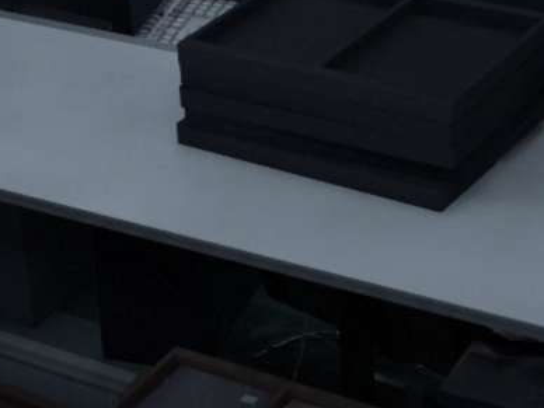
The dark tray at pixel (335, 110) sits 8ft from the camera.
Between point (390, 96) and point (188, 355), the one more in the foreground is point (390, 96).
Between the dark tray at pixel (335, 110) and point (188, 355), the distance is 2ft.
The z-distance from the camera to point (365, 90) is 8ft.
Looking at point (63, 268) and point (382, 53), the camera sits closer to point (382, 53).
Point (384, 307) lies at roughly 9ft from the camera.
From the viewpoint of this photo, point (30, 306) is 10ft away.
